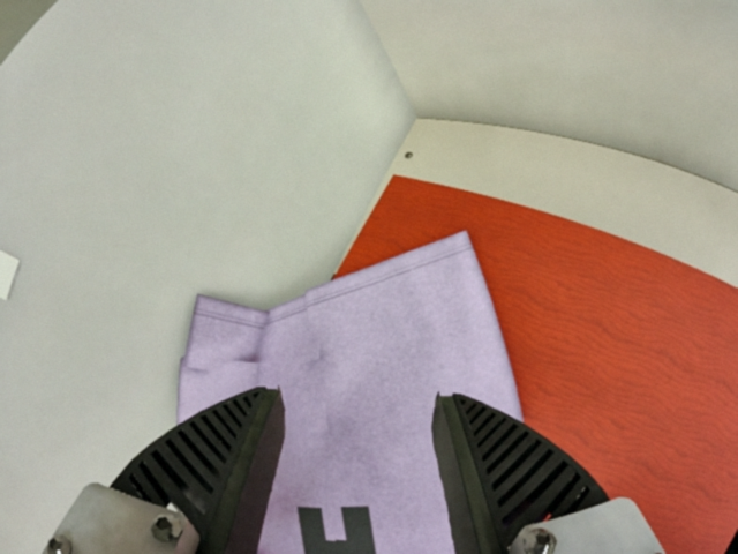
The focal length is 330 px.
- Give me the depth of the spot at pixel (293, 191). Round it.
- 35 cm
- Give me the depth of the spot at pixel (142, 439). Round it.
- 26 cm
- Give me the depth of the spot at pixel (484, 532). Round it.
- 5 cm
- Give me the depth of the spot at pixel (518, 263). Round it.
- 25 cm
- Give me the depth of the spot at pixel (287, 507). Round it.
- 24 cm
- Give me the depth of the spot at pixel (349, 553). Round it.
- 20 cm
